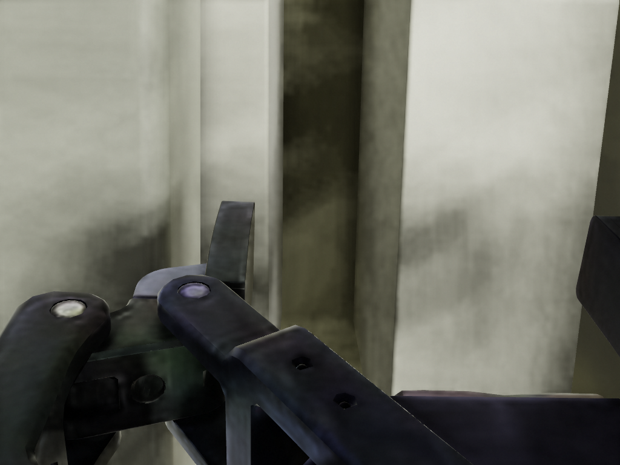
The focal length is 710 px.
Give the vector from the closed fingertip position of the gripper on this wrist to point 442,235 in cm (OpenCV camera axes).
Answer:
(1.8, 0.1, 5.6)

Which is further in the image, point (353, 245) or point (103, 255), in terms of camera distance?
point (353, 245)

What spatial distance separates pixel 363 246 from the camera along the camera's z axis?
1.161 feet

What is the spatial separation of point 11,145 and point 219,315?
0.080m

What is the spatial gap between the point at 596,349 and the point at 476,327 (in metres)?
0.081

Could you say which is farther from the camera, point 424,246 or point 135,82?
point 424,246

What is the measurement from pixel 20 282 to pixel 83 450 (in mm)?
68

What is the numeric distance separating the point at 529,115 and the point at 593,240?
0.232 feet

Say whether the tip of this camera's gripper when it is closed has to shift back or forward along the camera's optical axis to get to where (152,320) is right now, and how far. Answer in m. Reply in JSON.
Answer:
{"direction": "back", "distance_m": 0.055}

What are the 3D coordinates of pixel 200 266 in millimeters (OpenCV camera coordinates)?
(-21, 6, 134)

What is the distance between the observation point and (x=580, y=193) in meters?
0.224

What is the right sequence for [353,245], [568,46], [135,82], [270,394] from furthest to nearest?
[353,245] > [568,46] > [135,82] > [270,394]

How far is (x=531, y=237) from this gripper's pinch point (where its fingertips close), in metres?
0.074

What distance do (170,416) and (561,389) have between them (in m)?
0.168

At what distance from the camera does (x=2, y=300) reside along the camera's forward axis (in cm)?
16.8

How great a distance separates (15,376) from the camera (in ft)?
0.302

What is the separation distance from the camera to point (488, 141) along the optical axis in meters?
0.219

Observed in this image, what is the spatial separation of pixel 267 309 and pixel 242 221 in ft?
0.312

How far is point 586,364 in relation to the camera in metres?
0.297

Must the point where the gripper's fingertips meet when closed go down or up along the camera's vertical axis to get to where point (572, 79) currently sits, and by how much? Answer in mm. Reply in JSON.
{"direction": "up", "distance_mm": 46}

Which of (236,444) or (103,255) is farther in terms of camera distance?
(103,255)

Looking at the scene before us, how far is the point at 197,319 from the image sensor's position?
0.106m

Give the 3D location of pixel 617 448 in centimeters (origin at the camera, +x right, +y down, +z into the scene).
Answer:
(3.8, 2.7, 8.9)

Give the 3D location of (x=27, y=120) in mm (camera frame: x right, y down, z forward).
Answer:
(-63, -25, 157)

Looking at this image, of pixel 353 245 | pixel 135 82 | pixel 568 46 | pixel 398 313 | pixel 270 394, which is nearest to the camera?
pixel 270 394

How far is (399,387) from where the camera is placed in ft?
0.790

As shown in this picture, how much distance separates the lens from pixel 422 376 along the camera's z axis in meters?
0.240
